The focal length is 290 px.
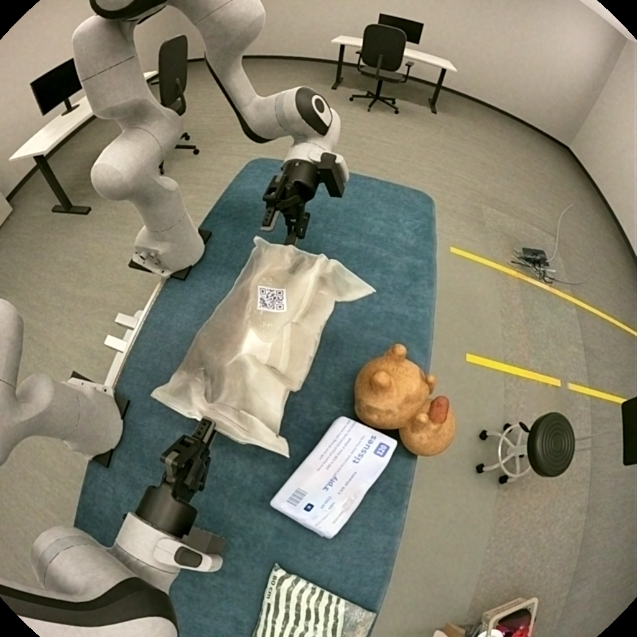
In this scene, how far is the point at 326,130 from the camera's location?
0.486 m

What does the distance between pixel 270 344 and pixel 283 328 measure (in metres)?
0.031

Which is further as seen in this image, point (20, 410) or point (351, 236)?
point (351, 236)

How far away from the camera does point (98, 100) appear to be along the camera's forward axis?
283 millimetres

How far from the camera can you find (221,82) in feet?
1.290

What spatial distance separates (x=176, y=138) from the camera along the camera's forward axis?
476 millimetres

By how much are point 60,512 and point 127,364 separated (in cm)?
134.6

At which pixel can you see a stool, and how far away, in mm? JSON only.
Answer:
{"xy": [555, 445], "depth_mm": 835}

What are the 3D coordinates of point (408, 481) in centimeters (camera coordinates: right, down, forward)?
(18.7, 33.8, 52.2)

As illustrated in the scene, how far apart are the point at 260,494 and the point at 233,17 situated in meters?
0.819

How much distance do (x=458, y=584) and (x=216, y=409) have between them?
155.4 cm

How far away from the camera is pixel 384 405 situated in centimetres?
48.8

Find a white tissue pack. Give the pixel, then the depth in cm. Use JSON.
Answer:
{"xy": [311, 494], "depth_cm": 42.9}

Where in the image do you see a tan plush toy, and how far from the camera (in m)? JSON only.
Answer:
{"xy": [401, 387], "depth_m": 0.493}

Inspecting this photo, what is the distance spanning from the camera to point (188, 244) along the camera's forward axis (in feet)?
2.203

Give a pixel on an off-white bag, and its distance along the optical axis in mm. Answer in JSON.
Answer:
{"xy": [286, 330], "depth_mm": 406}

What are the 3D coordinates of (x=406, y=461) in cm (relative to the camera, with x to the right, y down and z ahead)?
(18.4, 30.0, 54.1)

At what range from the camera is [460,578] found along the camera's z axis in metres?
0.915

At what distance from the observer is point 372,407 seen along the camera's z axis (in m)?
0.498

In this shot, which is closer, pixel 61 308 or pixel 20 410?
pixel 20 410

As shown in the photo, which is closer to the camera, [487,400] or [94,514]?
[94,514]
